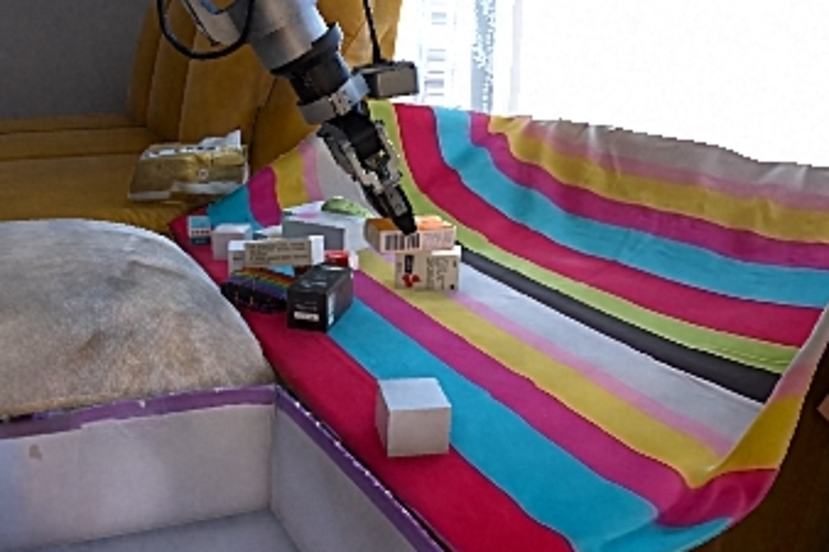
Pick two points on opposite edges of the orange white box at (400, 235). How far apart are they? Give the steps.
Real size ≈ 8.4 cm
Opposite edges: (363, 237), (456, 232)
Size in the image = √((456 − 363)² + (237 − 232)²) = 93 px
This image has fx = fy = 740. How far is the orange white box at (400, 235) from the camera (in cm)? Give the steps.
Distance = focal length × real size / size in the image = 740 × 8.4 / 93 = 66.8 cm
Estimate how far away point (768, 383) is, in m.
0.52
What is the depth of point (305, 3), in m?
0.56
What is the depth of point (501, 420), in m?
0.50
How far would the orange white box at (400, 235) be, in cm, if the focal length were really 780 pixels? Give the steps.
Distance = focal length × real size / size in the image = 780 × 8.4 / 93 = 70.5 cm
